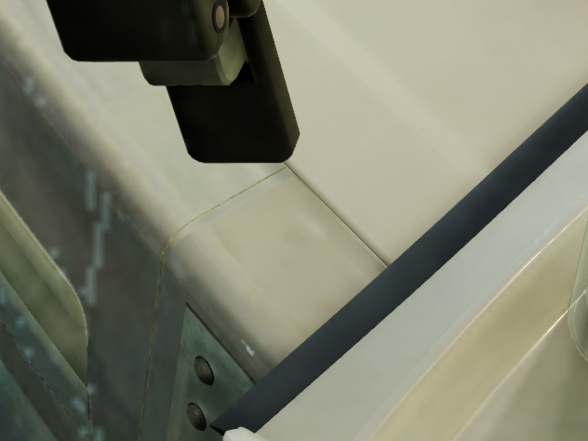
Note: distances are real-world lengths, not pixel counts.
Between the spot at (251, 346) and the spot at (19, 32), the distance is 14 cm.
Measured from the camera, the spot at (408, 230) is 60 cm away.
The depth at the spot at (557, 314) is 58 cm.
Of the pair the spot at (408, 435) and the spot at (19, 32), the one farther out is the spot at (19, 32).
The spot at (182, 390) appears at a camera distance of 62 cm.
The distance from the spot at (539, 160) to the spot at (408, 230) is 4 cm.
